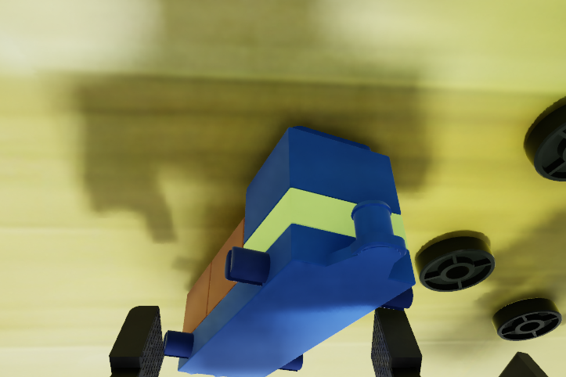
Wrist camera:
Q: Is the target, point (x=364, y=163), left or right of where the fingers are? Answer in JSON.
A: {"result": "right"}
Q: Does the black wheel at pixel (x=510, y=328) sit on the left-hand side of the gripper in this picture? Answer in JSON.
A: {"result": false}
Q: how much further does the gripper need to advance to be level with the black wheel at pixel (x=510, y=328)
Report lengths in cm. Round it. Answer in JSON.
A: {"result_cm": 6}
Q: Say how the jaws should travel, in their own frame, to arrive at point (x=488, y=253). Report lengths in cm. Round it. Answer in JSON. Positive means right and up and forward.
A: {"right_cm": 7, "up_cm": 1, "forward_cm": 3}
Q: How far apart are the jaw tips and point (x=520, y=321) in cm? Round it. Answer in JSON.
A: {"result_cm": 13}
